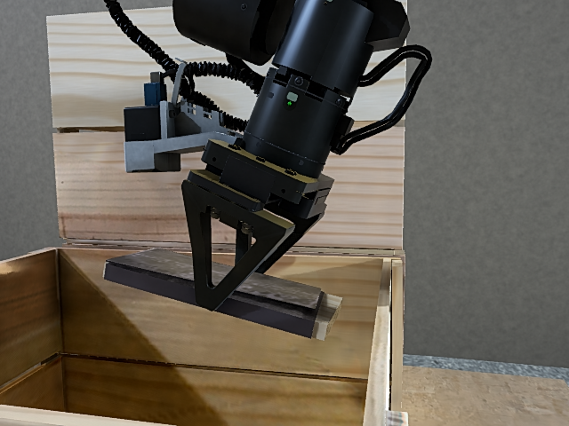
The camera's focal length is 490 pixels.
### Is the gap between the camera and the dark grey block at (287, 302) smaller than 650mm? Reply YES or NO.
YES

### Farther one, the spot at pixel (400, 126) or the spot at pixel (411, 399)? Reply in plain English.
Comparing the spot at pixel (411, 399) and the spot at pixel (400, 126), the more distant object is the spot at pixel (411, 399).

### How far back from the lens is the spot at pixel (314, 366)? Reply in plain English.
In camera coordinates, the spot at pixel (314, 366) has a depth of 449mm.

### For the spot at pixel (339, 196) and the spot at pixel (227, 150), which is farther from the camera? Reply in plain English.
From the camera's viewpoint, the farther of the spot at pixel (339, 196) and the spot at pixel (227, 150) is the spot at pixel (339, 196).

